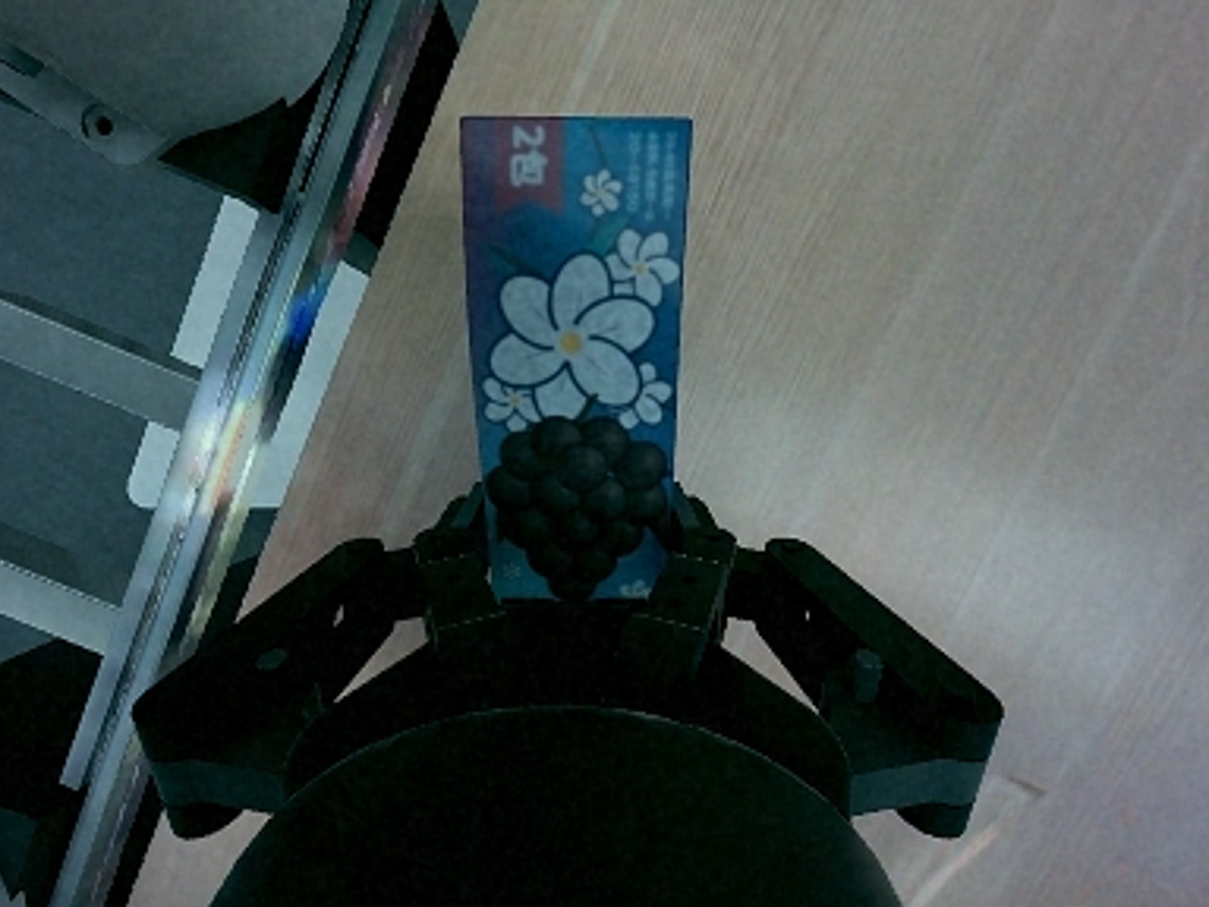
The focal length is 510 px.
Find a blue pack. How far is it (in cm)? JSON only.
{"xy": [536, 193], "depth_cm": 12.2}
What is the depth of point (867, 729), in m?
0.084
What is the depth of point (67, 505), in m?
0.997
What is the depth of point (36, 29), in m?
0.172
